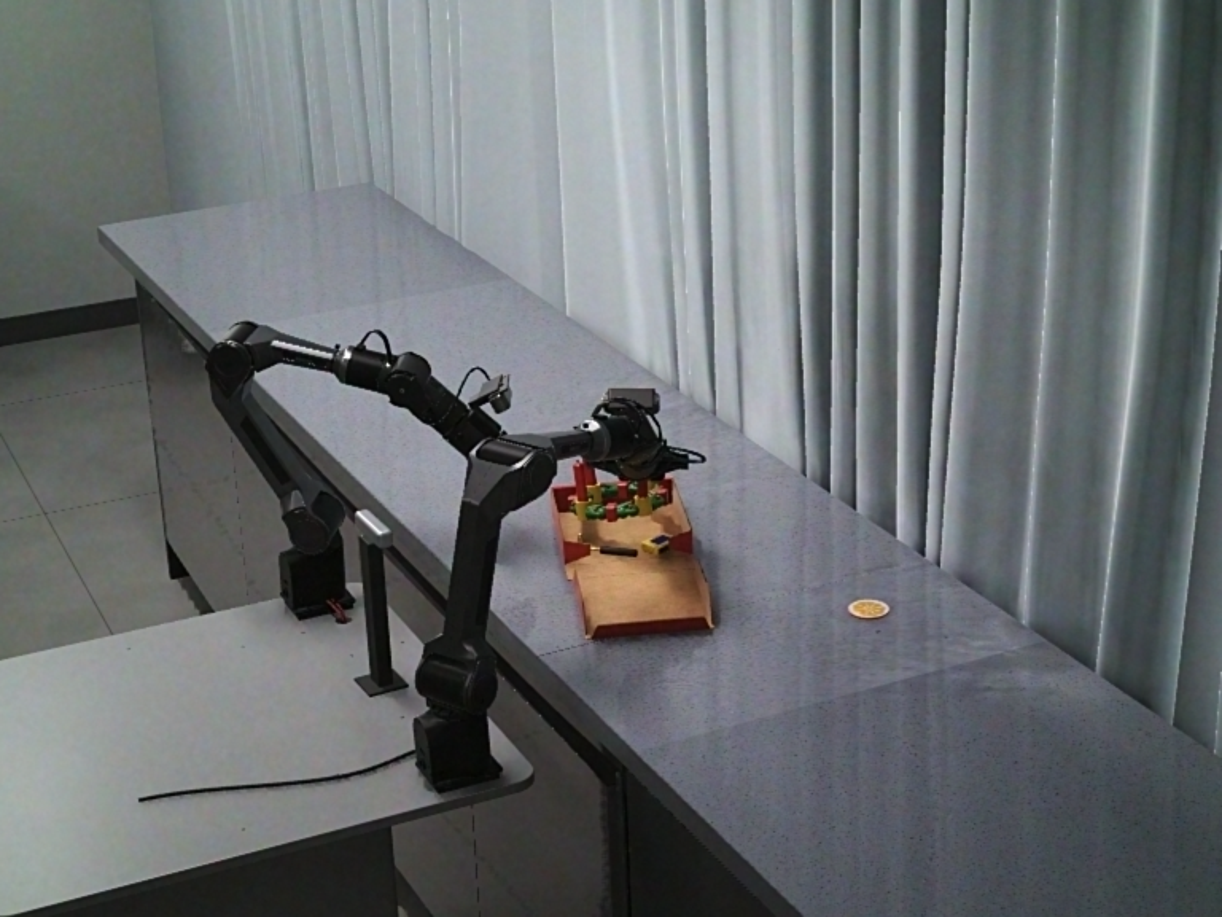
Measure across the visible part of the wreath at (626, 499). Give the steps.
Real size ≈ 14.7 cm
Opposite edges: (568, 504), (668, 497)
Size in the image = √((668 − 568)² + (504 − 497)²) = 100 px
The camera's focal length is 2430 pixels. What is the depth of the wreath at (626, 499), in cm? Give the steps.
Distance = focal length × real size ÷ size in the image = 2430 × 14.7 ÷ 100 = 357.2 cm
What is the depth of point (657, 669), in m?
3.20
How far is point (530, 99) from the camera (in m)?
4.50
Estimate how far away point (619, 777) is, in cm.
313.2
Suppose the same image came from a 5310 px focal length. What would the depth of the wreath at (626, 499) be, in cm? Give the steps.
Distance = focal length × real size ÷ size in the image = 5310 × 14.7 ÷ 100 = 780.6 cm
